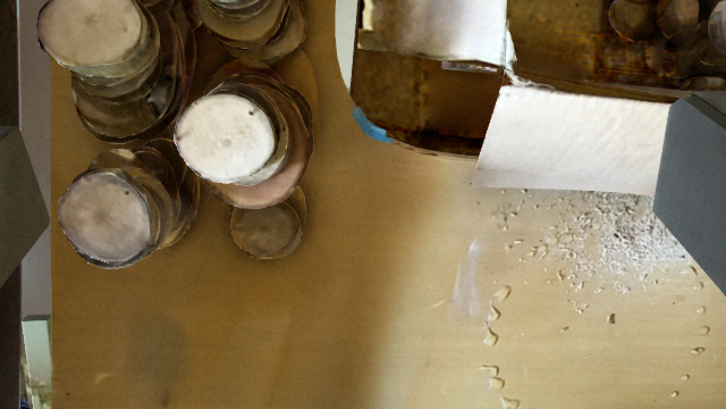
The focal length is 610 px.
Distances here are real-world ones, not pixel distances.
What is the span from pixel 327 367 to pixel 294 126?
0.19m

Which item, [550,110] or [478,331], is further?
[478,331]

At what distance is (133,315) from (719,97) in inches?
15.50

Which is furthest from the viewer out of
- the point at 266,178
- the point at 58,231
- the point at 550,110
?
the point at 58,231

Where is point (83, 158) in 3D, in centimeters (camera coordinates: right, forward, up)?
(-17.4, 37.8, 2.9)

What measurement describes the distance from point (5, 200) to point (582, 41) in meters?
0.46

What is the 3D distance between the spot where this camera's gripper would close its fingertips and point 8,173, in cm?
4.1

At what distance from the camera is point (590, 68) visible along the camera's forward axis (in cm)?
46.9

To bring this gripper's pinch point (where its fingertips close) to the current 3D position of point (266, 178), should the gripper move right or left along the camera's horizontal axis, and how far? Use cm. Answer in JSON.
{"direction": "left", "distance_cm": 4.8}

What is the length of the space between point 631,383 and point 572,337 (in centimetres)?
6.5

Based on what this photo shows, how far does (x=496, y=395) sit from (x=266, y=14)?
1.027 ft

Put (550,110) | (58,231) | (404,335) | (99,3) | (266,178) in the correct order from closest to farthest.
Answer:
(99,3) < (266,178) < (550,110) < (58,231) < (404,335)

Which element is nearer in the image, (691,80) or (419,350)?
(419,350)

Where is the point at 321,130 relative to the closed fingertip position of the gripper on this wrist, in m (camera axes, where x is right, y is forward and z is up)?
(-0.025, 0.313, 0.043)

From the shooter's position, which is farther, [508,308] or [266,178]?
[508,308]

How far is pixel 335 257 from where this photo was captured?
16.20 inches

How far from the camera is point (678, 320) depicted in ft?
1.49

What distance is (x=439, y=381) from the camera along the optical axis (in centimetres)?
44.2

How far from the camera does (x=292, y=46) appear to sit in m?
0.37

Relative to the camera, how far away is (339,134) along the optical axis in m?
0.39

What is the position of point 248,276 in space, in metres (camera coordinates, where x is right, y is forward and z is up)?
(-0.077, 0.407, -0.048)

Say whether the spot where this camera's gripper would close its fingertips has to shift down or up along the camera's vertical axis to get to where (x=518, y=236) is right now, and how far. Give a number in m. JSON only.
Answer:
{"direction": "down", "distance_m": 0.028}

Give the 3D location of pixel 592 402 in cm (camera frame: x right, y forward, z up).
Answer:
(17.5, 46.2, -15.1)

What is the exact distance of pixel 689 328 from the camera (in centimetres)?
45.8

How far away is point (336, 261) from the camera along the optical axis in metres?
0.41

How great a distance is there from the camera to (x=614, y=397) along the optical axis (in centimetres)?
46.3

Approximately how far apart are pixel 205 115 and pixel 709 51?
395 mm
